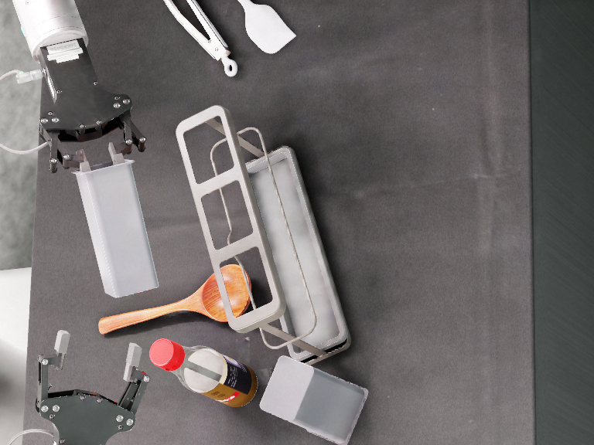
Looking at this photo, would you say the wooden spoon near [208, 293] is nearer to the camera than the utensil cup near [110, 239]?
Nope

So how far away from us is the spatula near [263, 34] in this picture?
8 feet

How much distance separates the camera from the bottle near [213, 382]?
7 feet

